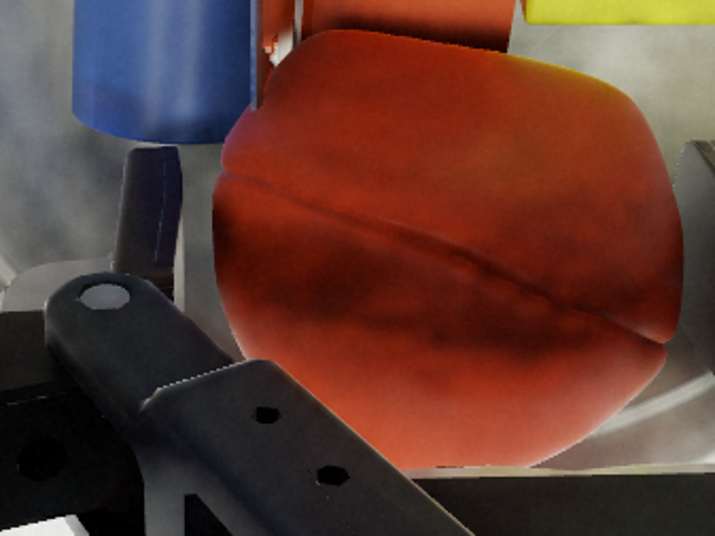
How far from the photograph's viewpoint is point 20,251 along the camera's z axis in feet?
0.499

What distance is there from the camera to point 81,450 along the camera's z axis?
115mm

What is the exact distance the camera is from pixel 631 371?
0.140 metres

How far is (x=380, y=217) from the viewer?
12.6 cm

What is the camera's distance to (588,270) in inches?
5.08

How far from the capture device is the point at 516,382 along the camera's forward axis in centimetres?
13.2

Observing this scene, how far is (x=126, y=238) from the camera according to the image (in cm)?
13.1

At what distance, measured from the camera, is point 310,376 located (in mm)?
140

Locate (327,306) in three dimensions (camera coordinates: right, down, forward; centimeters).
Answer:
(-0.3, 0.4, 13.1)

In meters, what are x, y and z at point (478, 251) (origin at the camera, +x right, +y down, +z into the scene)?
(0.012, -0.002, 0.126)

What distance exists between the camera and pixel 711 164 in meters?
0.157

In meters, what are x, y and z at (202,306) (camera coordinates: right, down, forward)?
(-0.022, 0.005, 0.176)
